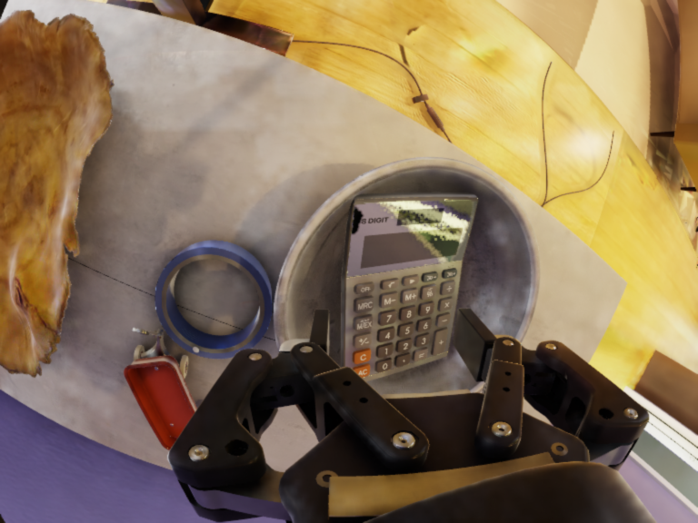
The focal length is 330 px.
lateral and vertical end effector move to the calculator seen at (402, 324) ... Right: 17 millimeters, then down: 32 millimeters
fingertip line-up move for the red toy wagon ... Left: 186 millimeters, then down: 87 millimeters
pixel (20, 320) left-right offset from the fingertips ... Left: 322 millimeters
pixel (70, 263) side-to-side offset from the fingertips ... Left: 269 millimeters
pixel (70, 263) vertical displacement from gripper boresight, wrist camera ... Up: 16 millimeters
gripper approach distance the calculator ... 59 millimeters
